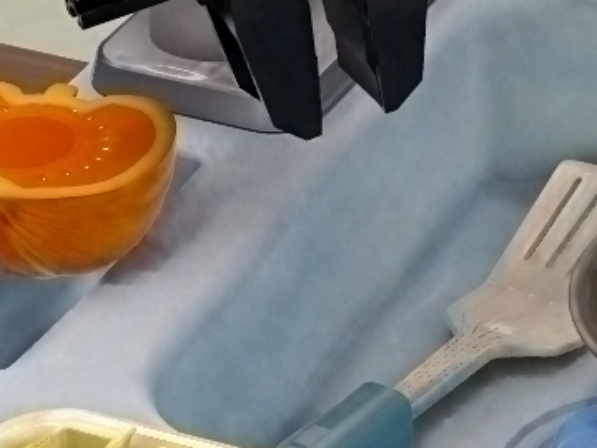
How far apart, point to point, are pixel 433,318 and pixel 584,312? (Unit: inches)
3.1
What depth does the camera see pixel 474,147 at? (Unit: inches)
34.8
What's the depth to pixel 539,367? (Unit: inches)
32.8
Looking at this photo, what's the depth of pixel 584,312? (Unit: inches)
30.7
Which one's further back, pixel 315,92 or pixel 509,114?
pixel 509,114
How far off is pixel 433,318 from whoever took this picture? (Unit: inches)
33.5
